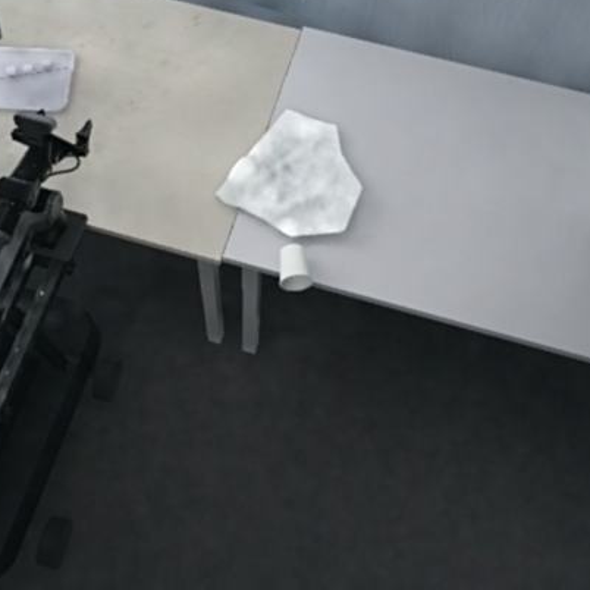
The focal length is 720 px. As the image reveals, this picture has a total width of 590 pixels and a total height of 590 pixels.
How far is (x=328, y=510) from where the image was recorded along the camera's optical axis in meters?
2.112

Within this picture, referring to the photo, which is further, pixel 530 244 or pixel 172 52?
pixel 172 52

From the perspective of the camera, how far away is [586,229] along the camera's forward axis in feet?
5.466

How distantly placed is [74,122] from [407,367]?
125.0cm

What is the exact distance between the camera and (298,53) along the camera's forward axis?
1.816 m

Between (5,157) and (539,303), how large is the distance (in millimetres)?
1262

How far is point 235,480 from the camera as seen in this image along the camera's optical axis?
83.66 inches

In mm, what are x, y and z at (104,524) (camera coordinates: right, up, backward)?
(-543, -654, -2053)

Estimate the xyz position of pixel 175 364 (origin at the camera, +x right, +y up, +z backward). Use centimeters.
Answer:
(-37.6, -21.8, -224.7)

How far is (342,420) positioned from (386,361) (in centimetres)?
23.9

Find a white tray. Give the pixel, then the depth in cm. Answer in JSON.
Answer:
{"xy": [52, 93], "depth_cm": 172.2}

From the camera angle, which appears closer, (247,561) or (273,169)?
(273,169)

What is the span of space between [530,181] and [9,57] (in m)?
1.320

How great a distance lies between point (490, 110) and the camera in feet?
5.844

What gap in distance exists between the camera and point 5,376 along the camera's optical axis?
4.721 feet

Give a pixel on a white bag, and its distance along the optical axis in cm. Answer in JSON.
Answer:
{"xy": [323, 184], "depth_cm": 162.1}

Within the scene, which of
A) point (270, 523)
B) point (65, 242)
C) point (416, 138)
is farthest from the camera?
point (270, 523)

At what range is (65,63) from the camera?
175.9 centimetres

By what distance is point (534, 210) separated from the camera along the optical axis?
5.503ft
